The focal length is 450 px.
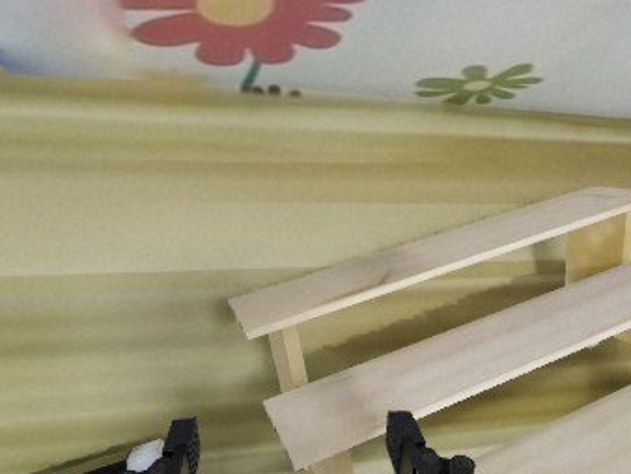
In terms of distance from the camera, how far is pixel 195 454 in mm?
154

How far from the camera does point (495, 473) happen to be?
223mm

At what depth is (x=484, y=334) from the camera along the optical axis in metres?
0.272

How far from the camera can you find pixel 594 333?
0.255 m

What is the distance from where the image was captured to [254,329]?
0.777 feet

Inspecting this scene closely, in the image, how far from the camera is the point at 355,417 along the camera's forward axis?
219mm

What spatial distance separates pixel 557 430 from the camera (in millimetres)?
245
